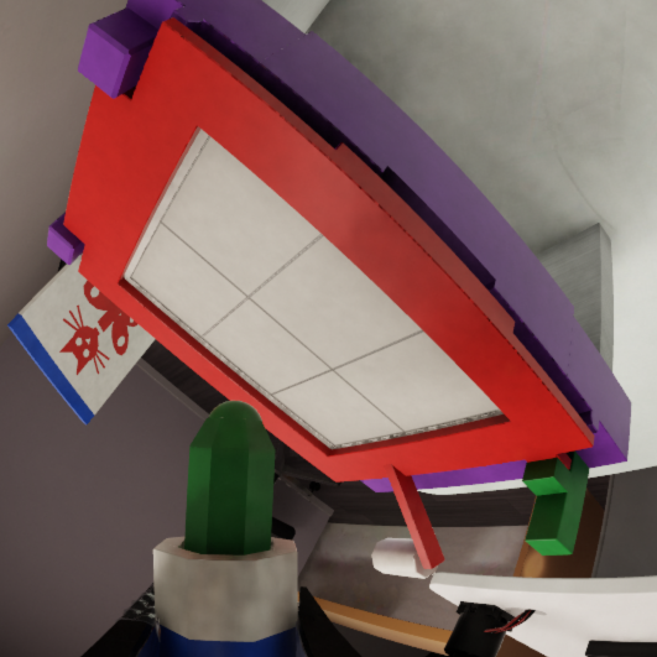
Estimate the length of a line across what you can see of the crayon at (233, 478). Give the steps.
True size: about 1.7 cm
Edge pixels: (188, 476), (273, 480)
Size in pixels = sqrt((273 - 188)^2 + (480 - 476)^2) = 85 px
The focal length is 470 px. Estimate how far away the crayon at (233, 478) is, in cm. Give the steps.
Depth = focal length * true size / size in pixels = 470 * 1.7 / 85 = 9.4 cm
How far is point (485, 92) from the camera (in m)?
0.17
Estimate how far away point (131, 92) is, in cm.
10.6
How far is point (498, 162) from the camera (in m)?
0.19
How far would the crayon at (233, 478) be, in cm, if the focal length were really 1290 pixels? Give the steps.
Depth = focal length * true size / size in pixels = 1290 * 1.7 / 85 = 25.8 cm
